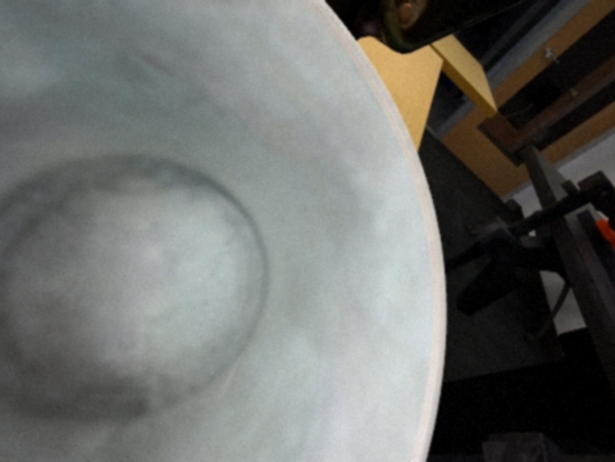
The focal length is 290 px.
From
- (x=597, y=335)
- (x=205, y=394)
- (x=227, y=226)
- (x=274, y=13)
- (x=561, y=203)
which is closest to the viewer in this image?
(x=274, y=13)

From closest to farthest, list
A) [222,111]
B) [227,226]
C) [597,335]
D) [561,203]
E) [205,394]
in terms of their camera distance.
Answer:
[222,111] → [205,394] → [227,226] → [597,335] → [561,203]

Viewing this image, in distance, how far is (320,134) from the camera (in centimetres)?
4.8

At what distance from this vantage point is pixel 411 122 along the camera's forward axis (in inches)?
15.80

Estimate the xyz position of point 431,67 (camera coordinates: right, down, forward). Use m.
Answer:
(0.315, -0.410, 0.681)

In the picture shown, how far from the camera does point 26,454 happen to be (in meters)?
0.070

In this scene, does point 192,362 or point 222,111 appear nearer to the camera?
point 222,111

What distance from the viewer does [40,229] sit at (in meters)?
0.096

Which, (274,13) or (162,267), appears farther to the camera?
(162,267)

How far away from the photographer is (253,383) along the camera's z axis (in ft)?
0.254

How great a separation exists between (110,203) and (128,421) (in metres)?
0.066

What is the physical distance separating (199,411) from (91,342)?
0.136 ft

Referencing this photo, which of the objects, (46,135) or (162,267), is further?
(162,267)

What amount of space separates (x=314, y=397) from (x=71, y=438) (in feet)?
0.226

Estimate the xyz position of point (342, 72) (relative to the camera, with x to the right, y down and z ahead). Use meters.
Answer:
(0.005, -0.022, 0.039)

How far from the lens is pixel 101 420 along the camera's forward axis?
89 millimetres

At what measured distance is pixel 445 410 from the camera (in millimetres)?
334

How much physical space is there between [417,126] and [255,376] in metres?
0.418

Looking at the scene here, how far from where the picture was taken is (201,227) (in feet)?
0.365

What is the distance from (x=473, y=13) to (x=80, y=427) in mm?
145

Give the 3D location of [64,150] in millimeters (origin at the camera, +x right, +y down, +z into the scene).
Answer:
(-64, -22, 86)

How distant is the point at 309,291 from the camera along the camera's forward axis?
72 millimetres

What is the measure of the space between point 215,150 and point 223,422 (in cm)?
6.9
